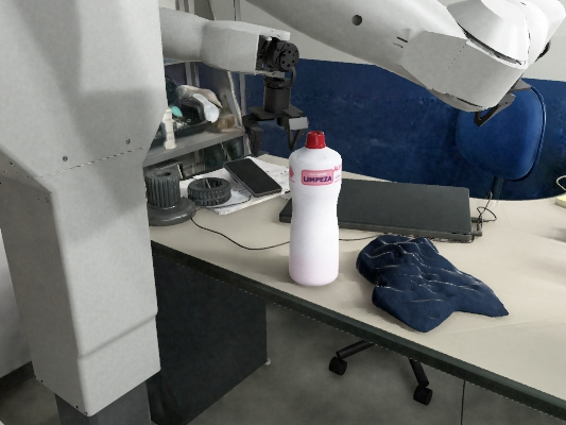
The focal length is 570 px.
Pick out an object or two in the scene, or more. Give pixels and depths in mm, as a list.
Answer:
- dark grey ridged cylinder (165, 201): 1186 mm
- white cleaner bottle (307, 228): 906 mm
- dark blue cloth (387, 265): 926 mm
- dark gear ring (196, 197): 1255 mm
- black phone (257, 184): 1336 mm

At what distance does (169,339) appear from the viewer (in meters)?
1.504

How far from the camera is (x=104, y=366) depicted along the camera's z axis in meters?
0.909

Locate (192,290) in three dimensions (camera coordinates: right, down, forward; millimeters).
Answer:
(-243, 210, 1533)

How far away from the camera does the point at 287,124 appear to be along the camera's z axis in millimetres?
1167

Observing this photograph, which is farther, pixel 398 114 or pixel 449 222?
pixel 398 114

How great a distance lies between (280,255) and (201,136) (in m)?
1.351

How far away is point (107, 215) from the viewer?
2.735 ft

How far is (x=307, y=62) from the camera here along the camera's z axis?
222.4 cm

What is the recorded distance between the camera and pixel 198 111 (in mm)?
2424

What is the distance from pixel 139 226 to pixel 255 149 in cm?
43.1

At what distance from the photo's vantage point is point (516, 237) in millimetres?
1115

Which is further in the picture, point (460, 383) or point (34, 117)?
point (460, 383)

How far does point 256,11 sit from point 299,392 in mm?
1475

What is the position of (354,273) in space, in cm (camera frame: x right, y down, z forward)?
(12.2, 10.5, 98.6)

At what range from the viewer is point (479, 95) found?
62.9 centimetres

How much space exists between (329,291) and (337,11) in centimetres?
48.7
